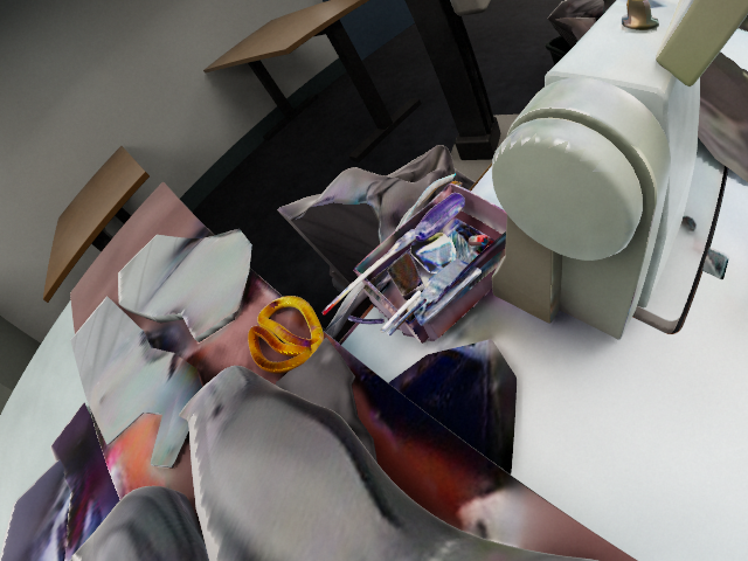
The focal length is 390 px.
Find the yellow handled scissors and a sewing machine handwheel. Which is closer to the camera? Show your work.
Yellow handled scissors: pixel (265, 329), depth ≈ 41.3 cm
Sewing machine handwheel: pixel (540, 168), depth ≈ 17.3 cm
Compare the depths: 17.3 < 41.3
Closer: sewing machine handwheel
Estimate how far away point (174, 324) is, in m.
0.520
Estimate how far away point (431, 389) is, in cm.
33.4
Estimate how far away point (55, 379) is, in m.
0.751
